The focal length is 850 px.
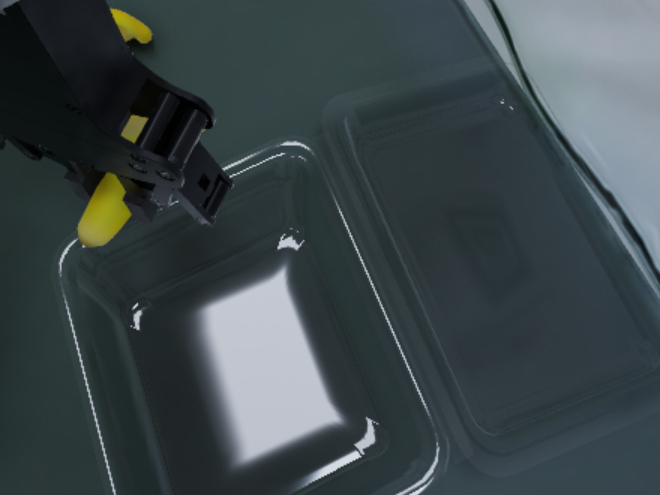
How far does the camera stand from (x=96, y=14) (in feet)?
0.714

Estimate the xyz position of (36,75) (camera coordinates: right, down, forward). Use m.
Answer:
(-0.078, -0.046, 0.219)

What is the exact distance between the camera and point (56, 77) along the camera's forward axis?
0.705ft

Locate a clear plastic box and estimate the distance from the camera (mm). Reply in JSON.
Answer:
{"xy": [251, 372], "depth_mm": 380}

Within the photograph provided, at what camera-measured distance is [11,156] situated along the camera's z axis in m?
0.426

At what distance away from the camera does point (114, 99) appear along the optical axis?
0.791 ft

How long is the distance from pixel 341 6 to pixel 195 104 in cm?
22.1

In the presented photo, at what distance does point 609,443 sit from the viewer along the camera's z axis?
0.366 metres

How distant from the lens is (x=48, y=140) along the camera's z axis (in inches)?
10.45

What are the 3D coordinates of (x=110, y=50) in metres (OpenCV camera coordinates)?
(-0.062, -0.055, 0.232)

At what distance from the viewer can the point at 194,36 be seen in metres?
0.447

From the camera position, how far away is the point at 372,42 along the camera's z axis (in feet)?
1.447
